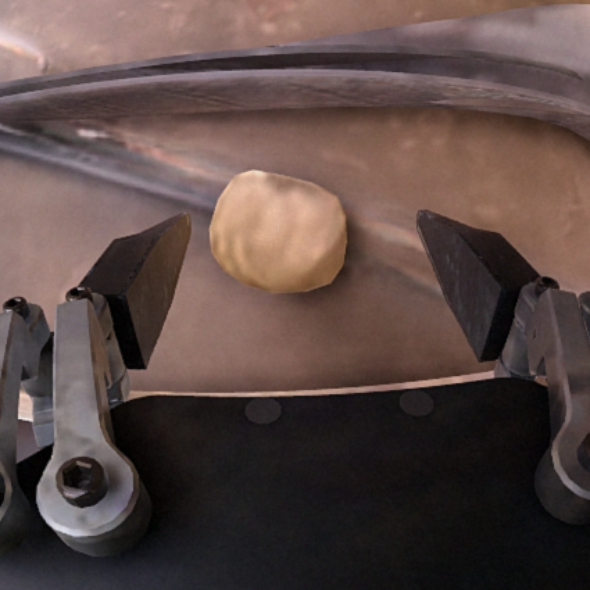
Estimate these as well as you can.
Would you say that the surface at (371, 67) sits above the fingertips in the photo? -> yes
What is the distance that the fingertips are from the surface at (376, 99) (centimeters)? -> 6
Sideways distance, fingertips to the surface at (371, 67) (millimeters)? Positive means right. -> 28
